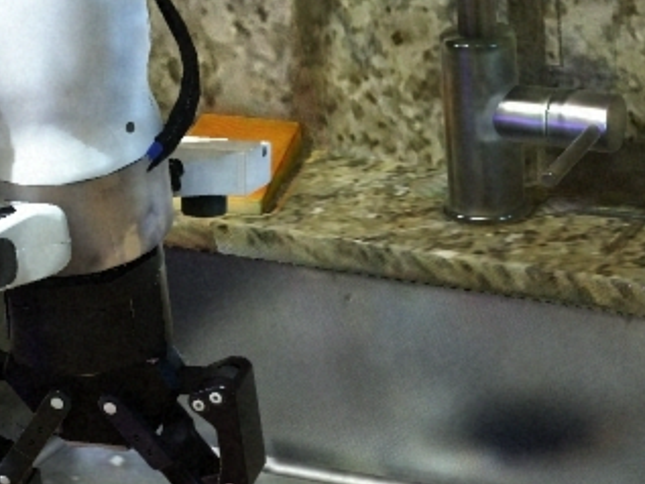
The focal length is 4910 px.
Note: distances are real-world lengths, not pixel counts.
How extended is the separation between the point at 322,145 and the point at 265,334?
0.485 ft

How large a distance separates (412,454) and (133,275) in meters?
0.784

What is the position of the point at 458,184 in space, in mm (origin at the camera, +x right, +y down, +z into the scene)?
(80, -34, 2887)

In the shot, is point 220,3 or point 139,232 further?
point 220,3

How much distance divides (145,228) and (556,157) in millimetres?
837

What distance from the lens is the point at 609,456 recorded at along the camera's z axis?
2.840 meters

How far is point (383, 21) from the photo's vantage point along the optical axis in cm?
296.1

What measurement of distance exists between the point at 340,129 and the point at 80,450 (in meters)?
0.253

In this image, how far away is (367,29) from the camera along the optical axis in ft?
9.740

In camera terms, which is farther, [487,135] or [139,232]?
[487,135]

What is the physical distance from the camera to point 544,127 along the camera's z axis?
2.853m

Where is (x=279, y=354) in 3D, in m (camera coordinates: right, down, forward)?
(-0.026, 0.067, 2.930)

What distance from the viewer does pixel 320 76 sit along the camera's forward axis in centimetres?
299.8

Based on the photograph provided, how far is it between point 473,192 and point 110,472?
0.290 meters

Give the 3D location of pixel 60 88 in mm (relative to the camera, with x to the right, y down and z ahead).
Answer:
(-111, -65, 2078)

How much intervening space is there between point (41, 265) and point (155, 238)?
54mm

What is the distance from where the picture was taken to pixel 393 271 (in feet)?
9.408

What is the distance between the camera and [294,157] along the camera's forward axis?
2.994 metres

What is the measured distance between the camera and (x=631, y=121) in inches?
114.20

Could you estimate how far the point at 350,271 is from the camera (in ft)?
9.456
